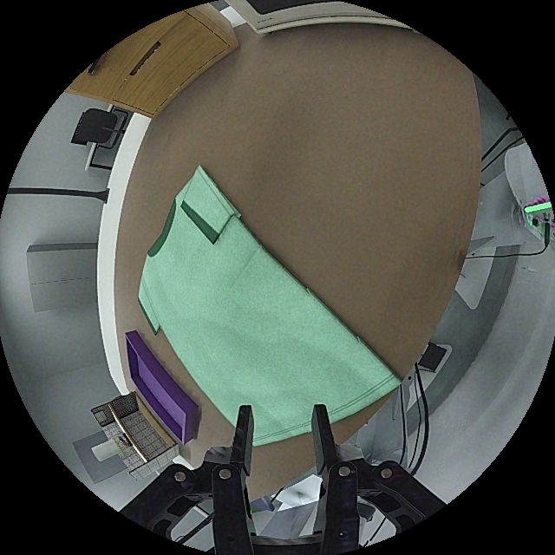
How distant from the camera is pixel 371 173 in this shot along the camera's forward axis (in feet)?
0.541

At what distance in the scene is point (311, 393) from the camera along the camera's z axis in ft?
0.693

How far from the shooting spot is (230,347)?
10.45 inches

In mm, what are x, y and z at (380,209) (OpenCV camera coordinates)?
(101, -67, 166)

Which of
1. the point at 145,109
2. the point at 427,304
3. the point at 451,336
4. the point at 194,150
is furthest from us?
the point at 451,336

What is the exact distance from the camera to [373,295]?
17.7cm

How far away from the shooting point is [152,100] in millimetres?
300

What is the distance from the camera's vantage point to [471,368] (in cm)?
53.1

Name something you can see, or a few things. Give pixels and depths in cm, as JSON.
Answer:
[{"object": "box", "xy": [179, 421], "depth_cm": 40.7}, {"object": "shelf", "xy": [125, 414], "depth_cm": 55.7}]

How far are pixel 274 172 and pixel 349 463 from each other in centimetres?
26.6

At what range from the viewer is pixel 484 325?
1.828ft

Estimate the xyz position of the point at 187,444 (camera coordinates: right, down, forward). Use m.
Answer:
(-0.302, 0.561, 0.437)

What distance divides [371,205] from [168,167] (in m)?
0.393

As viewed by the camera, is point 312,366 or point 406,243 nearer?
point 406,243

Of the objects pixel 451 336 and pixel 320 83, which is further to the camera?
pixel 451 336

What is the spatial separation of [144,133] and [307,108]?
0.584m

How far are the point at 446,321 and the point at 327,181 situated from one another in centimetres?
95.5

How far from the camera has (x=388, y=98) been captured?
136 mm
